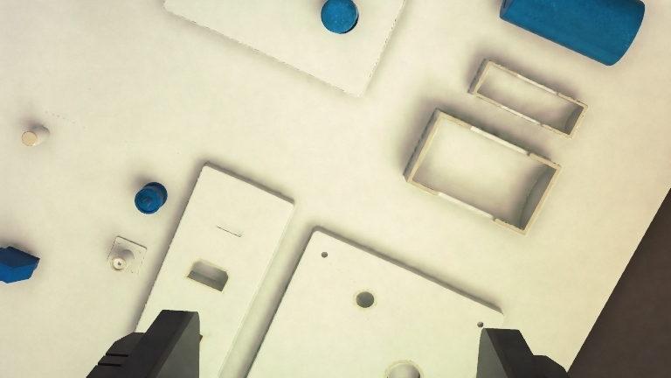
the surface at (125, 127) / the small blue peg at (147, 199) distance: 41 mm
the surface at (125, 127) camera depth: 402 mm
the small blue block at (22, 264) range from camera: 400 mm
larger camera distance the blue short cylinder at (347, 12) or the small blue peg at (147, 199): the small blue peg
3D distance between the small blue block at (22, 264) and the surface at (278, 294): 133 mm
